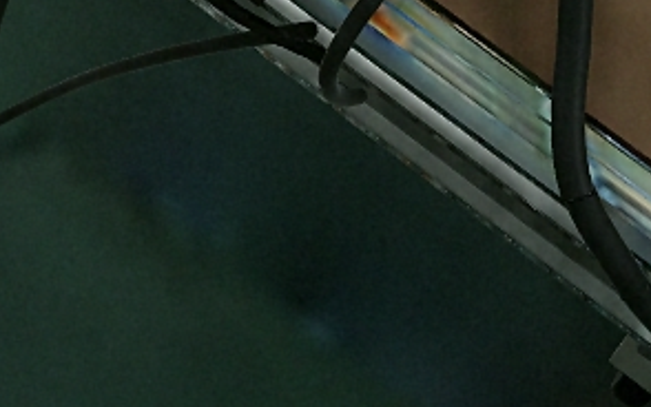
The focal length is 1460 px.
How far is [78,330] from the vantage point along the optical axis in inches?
46.42

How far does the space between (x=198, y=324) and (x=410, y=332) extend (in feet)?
0.559

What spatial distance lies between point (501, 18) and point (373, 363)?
752mm

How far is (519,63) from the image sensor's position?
42.8 centimetres

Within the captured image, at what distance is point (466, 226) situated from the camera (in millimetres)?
1167

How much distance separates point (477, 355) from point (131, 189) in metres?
0.309

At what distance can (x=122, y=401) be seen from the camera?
3.837 ft

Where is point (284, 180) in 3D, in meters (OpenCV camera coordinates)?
(-0.033, -0.019, 1.182)

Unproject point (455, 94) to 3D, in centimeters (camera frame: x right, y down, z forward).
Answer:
(3.8, -3.3, 43.1)

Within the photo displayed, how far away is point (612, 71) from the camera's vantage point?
1.393 ft

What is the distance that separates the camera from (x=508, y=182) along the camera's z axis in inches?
38.90

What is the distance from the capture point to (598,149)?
0.423 metres

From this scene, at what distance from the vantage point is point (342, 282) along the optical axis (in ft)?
3.833

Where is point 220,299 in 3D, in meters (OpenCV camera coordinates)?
(-0.084, 0.077, 1.174)

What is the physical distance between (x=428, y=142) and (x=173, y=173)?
10.52 inches

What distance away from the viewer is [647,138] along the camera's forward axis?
42.2 centimetres
